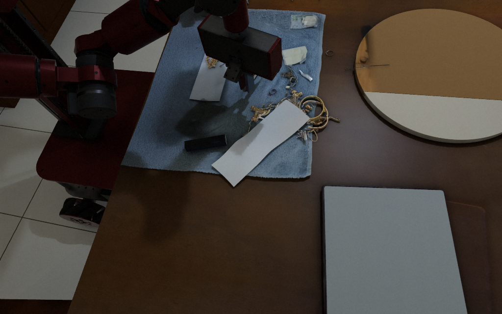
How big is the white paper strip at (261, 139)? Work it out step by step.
Physical size ≈ 22.7 cm
Opposite edges: (222, 175), (298, 107)
Apparent size = sqrt((298 - 222)^2 + (175 - 107)^2) = 102 px
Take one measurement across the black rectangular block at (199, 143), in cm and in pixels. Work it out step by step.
Physical size ≈ 9.3 cm
Opposite edges: (184, 146), (226, 139)
Apparent size = sqrt((226 - 184)^2 + (146 - 139)^2) = 43 px
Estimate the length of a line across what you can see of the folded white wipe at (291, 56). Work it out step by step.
Physical size ≈ 5.8 cm
Opposite edges: (282, 58), (306, 54)
Apparent size = sqrt((306 - 282)^2 + (58 - 54)^2) = 24 px
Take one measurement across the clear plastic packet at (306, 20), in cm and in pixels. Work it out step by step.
Physical size ≈ 7.2 cm
Opposite edges: (290, 22), (318, 20)
Apparent size = sqrt((318 - 290)^2 + (22 - 20)^2) = 28 px
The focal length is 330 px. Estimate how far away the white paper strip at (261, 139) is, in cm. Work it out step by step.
Depth = focal length * physical size / apparent size = 330 * 22.7 / 102 = 73.4 cm
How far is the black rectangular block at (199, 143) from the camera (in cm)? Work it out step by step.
Depth = focal length * physical size / apparent size = 330 * 9.3 / 43 = 71.4 cm
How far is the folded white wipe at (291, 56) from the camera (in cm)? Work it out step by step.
Depth = focal length * physical size / apparent size = 330 * 5.8 / 24 = 79.8 cm
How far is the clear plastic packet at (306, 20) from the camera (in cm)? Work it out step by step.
Depth = focal length * physical size / apparent size = 330 * 7.2 / 28 = 84.9 cm
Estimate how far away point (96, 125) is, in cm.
129.0
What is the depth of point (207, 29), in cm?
62.1
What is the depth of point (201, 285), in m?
0.604
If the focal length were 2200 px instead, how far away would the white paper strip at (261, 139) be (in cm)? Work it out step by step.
Depth = focal length * physical size / apparent size = 2200 * 22.7 / 102 = 489.6 cm
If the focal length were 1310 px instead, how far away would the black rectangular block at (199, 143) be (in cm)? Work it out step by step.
Depth = focal length * physical size / apparent size = 1310 * 9.3 / 43 = 283.3 cm
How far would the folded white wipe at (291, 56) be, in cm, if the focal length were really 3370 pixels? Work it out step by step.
Depth = focal length * physical size / apparent size = 3370 * 5.8 / 24 = 814.4 cm
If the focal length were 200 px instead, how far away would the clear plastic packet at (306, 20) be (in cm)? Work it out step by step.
Depth = focal length * physical size / apparent size = 200 * 7.2 / 28 = 51.4 cm
